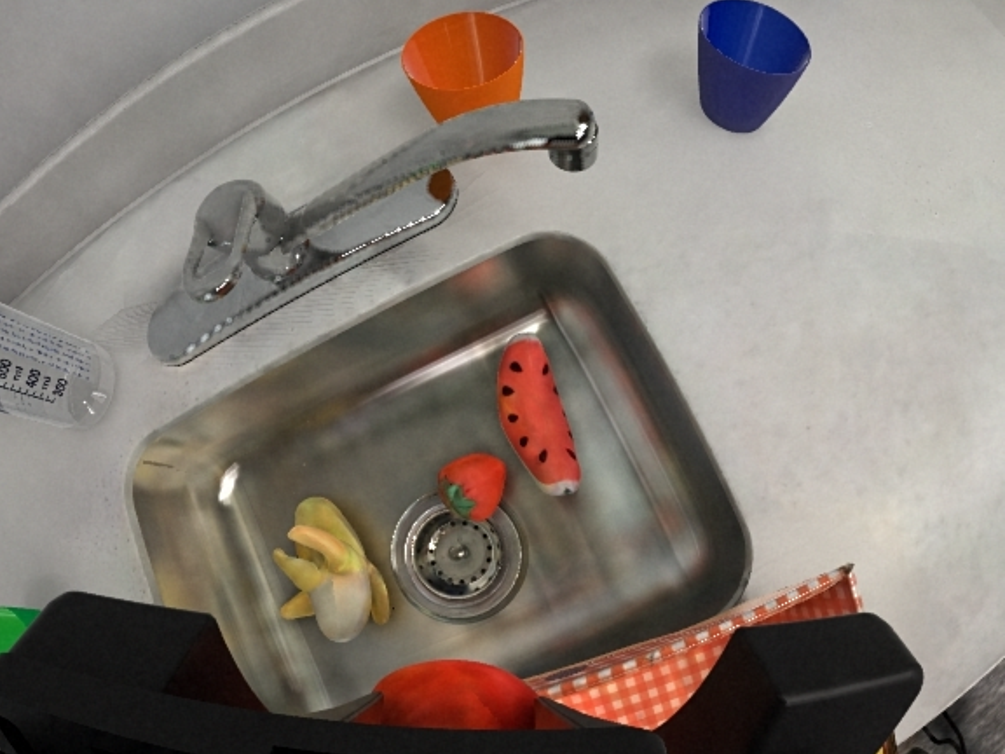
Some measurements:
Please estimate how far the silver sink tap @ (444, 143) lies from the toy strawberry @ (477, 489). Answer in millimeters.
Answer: Estimated: 278 millimeters.
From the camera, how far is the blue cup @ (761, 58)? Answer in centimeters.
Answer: 30.3 centimeters or so.
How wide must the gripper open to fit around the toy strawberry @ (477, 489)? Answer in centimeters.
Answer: It's about 5.1 centimeters across.
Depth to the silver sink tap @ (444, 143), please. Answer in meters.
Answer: 0.218 meters from the camera.
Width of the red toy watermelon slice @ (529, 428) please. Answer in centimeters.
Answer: Around 5.1 centimeters across.
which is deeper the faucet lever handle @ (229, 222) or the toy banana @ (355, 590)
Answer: The toy banana sits farther back.
